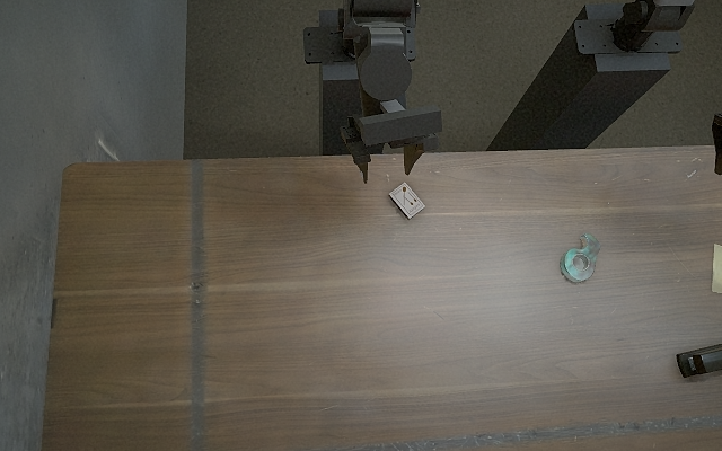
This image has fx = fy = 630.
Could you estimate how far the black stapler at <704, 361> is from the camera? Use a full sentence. Seen from the camera, the black stapler at <704, 361> lies at a depth of 96.5cm.
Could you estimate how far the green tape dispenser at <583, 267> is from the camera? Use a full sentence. Seen from the camera, the green tape dispenser at <583, 267> lies at a depth of 104.6cm.
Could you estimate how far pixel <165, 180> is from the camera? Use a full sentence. Seen from the camera, pixel <165, 180> lies at a depth of 104.2cm.
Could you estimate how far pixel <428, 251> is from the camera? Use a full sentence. Seen from the camera, pixel <428, 251> lies at a depth of 103.9cm.
